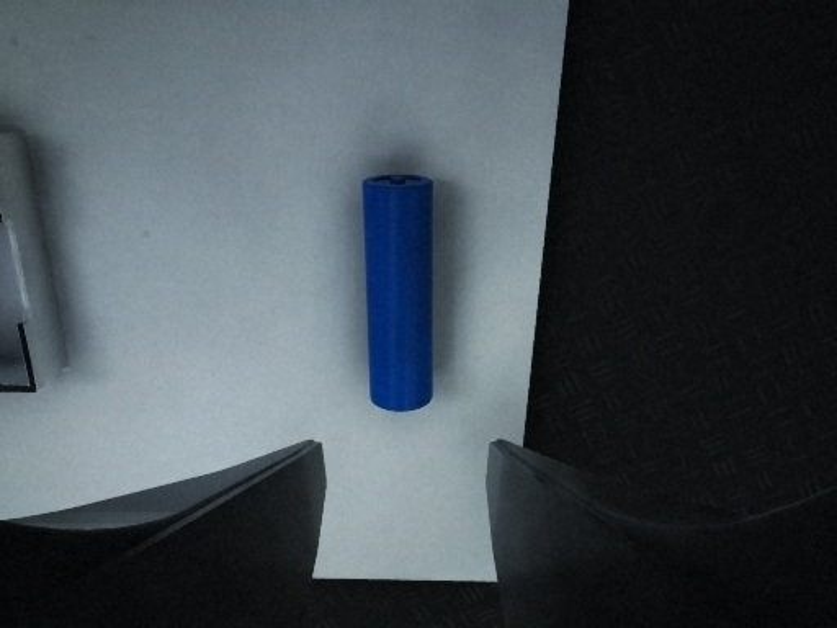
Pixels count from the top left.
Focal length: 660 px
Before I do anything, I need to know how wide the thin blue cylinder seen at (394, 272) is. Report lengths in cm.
1.4 cm.

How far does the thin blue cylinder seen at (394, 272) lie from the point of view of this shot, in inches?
5.2 in.

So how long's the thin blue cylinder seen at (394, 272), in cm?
5.0 cm.

